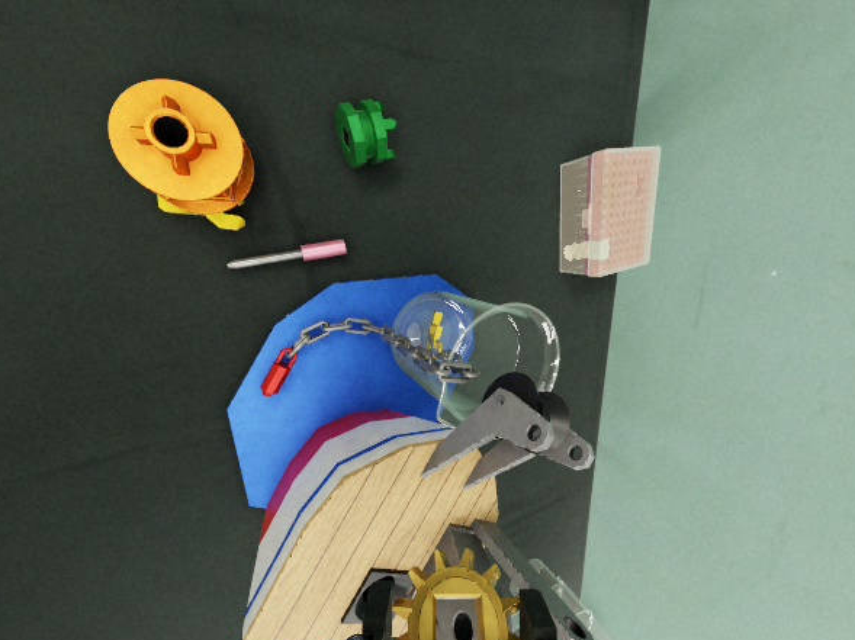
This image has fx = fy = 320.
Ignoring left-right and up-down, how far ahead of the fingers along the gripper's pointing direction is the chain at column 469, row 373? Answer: approximately 66 millimetres
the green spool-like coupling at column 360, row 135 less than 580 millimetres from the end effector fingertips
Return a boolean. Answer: true
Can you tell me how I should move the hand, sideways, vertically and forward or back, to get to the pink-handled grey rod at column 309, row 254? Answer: 100 millimetres left, 172 millimetres up and 114 millimetres forward
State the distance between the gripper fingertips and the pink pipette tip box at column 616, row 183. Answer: approximately 353 millimetres
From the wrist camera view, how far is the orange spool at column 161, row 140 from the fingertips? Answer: approximately 261 millimetres
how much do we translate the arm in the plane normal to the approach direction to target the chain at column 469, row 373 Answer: 13 millimetres right and 85 millimetres up
